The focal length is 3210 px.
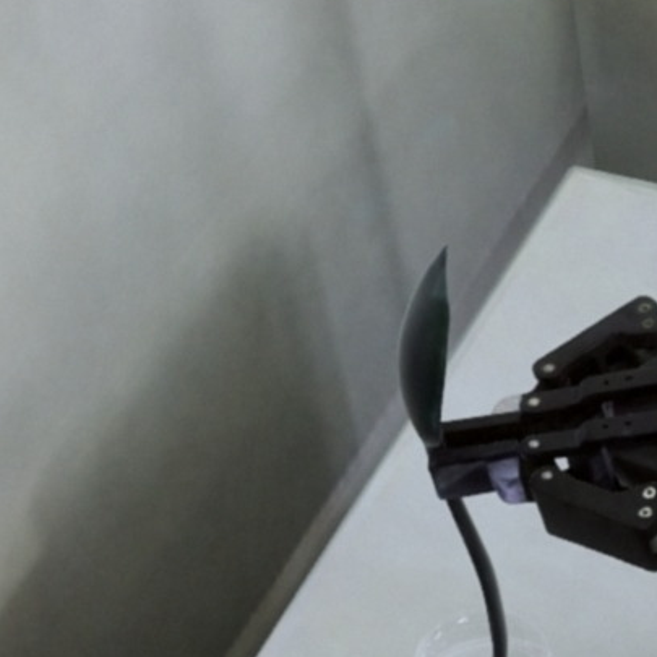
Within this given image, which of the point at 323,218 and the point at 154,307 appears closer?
the point at 154,307

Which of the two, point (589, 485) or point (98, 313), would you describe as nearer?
point (589, 485)

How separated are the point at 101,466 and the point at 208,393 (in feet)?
0.40

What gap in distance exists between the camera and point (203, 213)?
193.5 centimetres

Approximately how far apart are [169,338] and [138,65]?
188 mm

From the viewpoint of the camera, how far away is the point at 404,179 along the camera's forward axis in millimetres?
2175

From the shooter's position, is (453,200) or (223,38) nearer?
(223,38)

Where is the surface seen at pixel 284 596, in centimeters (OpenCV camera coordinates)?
(-2.9, 18.0, 215.7)

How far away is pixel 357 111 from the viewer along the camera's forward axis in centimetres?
208.8

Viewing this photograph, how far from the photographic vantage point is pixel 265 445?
2.08 m

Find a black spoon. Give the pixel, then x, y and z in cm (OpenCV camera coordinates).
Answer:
[417,356], at (3.4, 1.1, 123.4)

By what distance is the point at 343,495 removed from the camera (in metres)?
2.20

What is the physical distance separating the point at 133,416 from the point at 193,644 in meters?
0.21

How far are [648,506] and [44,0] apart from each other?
61.5 cm

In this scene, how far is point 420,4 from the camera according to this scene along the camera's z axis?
2136 mm

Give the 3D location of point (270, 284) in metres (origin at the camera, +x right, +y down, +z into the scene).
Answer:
(-0.037, -0.028, 2.034)

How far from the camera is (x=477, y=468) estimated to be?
4.208ft

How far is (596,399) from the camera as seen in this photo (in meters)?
1.28
